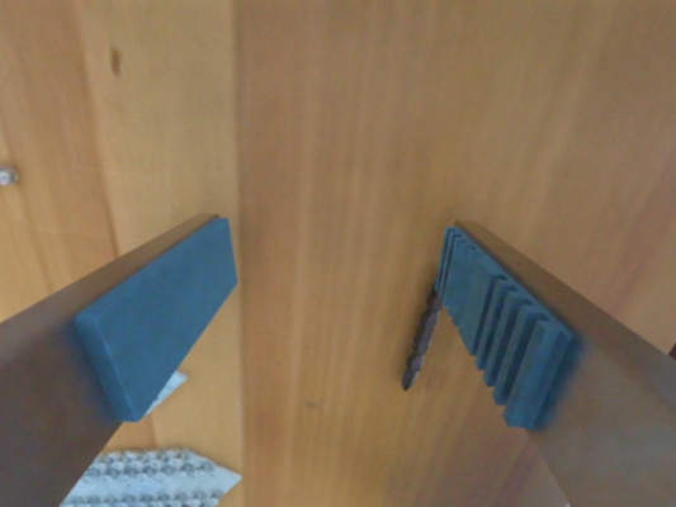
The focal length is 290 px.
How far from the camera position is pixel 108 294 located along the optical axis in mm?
44

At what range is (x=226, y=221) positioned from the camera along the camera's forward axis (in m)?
0.080

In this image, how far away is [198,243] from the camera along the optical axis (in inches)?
2.58

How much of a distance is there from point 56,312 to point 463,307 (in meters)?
0.072

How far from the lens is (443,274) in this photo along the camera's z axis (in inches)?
3.13

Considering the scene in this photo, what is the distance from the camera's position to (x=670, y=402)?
0.026 metres

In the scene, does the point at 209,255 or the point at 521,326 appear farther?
the point at 209,255

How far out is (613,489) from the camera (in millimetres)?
31

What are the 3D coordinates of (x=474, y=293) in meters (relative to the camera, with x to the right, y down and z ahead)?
(0.029, 0.009, 0.060)

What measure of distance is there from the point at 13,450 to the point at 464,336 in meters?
0.072

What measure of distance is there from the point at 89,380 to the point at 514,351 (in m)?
0.064

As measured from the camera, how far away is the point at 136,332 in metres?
0.047

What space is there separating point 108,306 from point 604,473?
0.220 feet

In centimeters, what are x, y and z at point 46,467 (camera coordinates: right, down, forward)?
(-3.6, 2.6, 3.6)

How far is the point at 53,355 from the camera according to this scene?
3.7 cm

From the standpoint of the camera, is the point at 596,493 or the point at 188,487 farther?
the point at 188,487

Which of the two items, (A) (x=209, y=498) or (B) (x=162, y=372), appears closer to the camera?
(B) (x=162, y=372)

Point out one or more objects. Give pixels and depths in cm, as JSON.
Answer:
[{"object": "bracket", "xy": [202, 489], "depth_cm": 16.4}]
